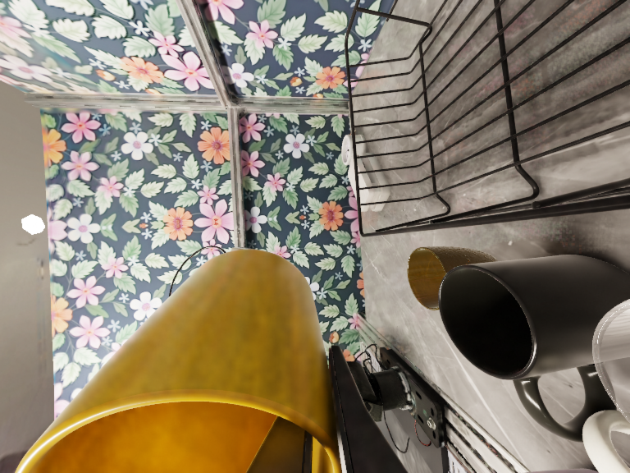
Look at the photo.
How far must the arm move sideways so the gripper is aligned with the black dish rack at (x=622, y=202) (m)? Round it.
0.11 right
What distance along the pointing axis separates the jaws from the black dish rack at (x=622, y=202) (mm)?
12
